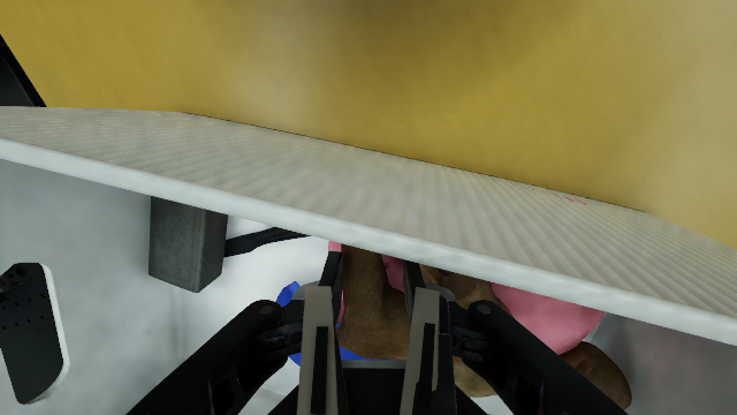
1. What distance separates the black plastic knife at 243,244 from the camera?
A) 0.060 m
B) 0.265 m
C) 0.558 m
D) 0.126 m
B
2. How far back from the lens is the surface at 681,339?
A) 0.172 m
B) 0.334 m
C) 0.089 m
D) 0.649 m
A
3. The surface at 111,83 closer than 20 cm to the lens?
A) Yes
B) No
B
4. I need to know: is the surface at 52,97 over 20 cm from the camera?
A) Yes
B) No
A
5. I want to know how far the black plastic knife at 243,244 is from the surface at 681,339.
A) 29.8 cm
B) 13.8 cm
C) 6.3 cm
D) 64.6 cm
A
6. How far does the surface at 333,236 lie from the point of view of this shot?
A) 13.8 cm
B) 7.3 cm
B
